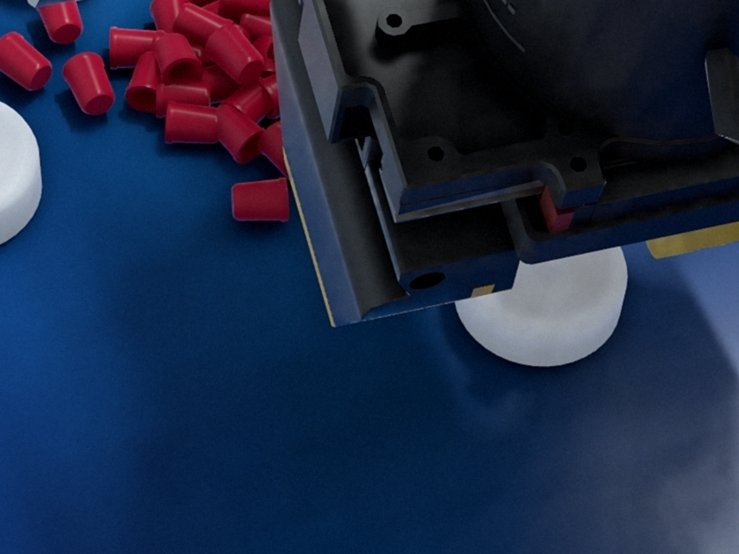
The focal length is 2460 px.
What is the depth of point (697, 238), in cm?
44.0
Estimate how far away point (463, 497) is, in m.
0.45
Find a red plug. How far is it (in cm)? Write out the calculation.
Pixel: (263, 204)
Edges: (231, 202), (288, 199)
Size in pixels = sqrt((288 - 231)^2 + (202 - 199)^2) = 57 px
Physical size: about 1.1 cm
Distance from the camera = focal length * physical size / size in pixels = 2460 * 1.1 / 57 = 47.5 cm
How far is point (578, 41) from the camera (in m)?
0.34
